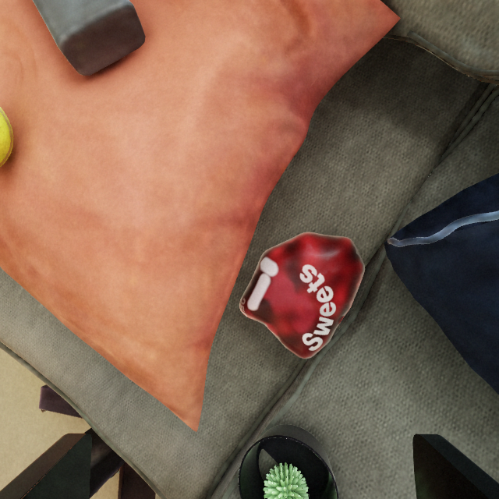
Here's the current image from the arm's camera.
Which way should you move, and how far in each direction, so you point directly at point [487, 223]?
right 12.2 cm; up 7.8 cm
camera view, up or down, to get the fingers pointed at the green spiky ball @ [282, 477]
down
If the end effector travels 8 cm straight along where it's pointed, does it stop short of point [487, 223]?
no
Measure the sideways offset of the green spiky ball @ [282, 477] from the jaws.
right 2.8 cm
To line the hand up with point [197, 25], how far left or right, and how far up or down?
left 3.5 cm; up 21.4 cm
gripper-frame offset to point [428, 79]?
right 18.6 cm; up 25.3 cm; forward 18.2 cm
